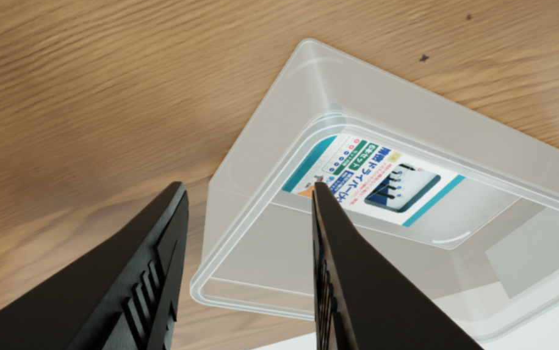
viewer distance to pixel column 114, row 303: 9.1 centimetres.
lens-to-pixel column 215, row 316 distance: 57.7 centimetres.
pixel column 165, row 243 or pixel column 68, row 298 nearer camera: Pixel column 68, row 298.
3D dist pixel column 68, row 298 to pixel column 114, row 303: 0.9 centimetres.
